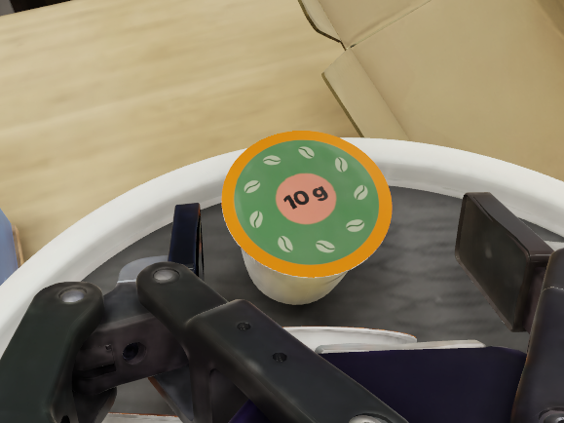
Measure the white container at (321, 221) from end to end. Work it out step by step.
Physical size ≈ 5.0 cm
Edge pixels: (243, 259), (364, 153)
Size in the image = √((364 - 243)² + (259 - 153)²) = 161 px
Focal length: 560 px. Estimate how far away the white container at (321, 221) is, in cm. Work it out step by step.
Depth = focal length · physical size / size in the image = 560 · 5.0 / 161 = 17.4 cm
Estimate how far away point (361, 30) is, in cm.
33.8
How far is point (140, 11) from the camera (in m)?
0.55
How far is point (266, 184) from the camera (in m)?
0.17
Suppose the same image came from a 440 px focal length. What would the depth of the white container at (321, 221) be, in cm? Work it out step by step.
Depth = focal length · physical size / size in the image = 440 · 5.0 / 161 = 13.7 cm
